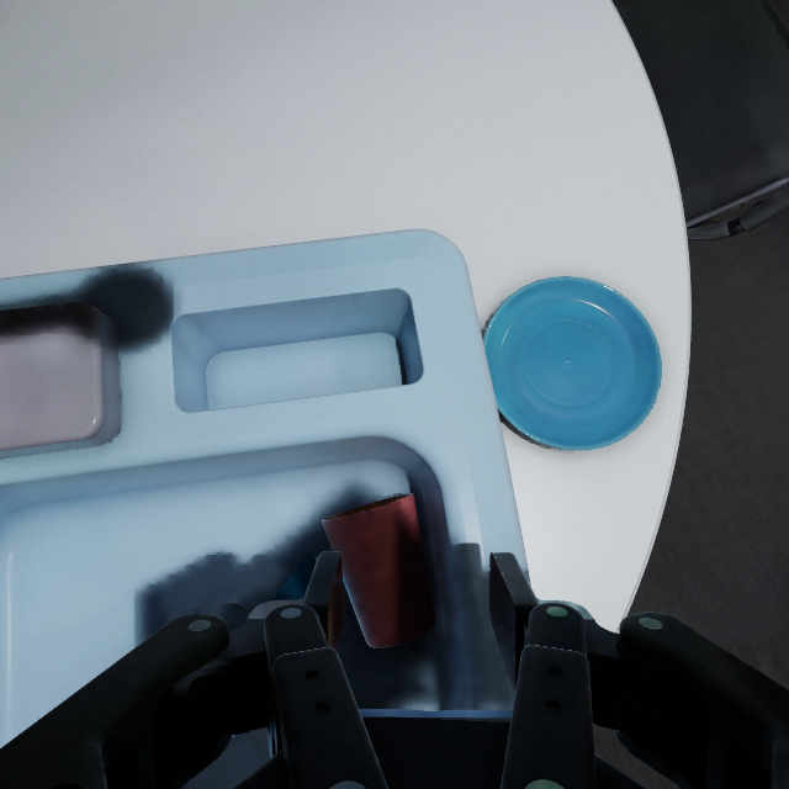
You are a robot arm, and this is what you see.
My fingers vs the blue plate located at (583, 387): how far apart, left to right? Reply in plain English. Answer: 9.9 cm to the right, more or less.
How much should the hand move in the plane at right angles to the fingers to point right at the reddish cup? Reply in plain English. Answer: Move 0.5 cm to the left and 2.5 cm down to align with the reddish cup.
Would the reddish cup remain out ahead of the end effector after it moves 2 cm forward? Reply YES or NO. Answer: YES.
